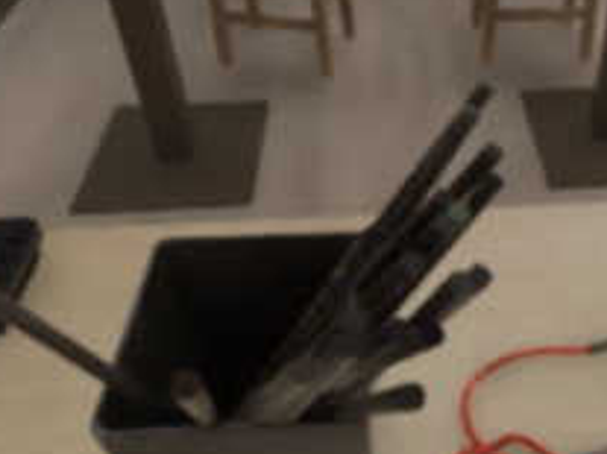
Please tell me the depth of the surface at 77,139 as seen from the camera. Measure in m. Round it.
1.9
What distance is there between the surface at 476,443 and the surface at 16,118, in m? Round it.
1.8
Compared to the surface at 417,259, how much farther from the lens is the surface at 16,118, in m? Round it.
1.8
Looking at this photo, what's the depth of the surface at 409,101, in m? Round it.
1.9
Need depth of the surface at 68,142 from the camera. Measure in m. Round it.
1.9
